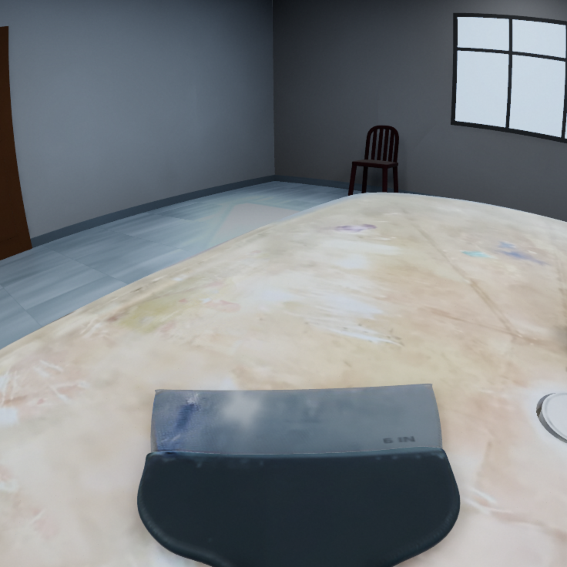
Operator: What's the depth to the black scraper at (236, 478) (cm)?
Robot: 16.1 centimeters
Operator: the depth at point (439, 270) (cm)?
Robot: 40.6 centimeters
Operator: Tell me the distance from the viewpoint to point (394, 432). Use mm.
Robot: 188 millimeters
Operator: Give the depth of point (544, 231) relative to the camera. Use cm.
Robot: 58.3 centimeters
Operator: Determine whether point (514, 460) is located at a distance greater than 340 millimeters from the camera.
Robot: nope
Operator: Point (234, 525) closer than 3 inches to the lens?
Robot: nope
